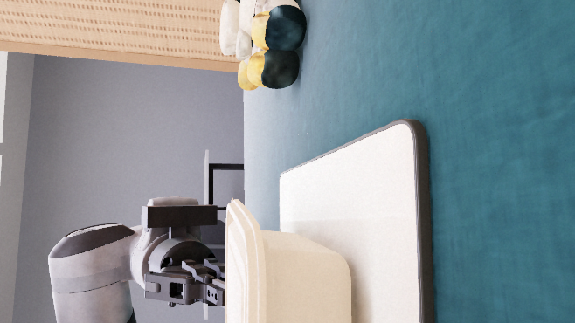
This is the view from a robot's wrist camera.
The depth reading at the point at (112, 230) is 21.8 inches.
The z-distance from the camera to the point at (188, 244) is 19.2 inches.
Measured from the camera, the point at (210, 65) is 49.6 inches away.
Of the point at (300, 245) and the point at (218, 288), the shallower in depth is the point at (300, 245).
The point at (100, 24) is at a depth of 44.3 inches.
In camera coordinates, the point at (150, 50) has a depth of 47.3 inches.
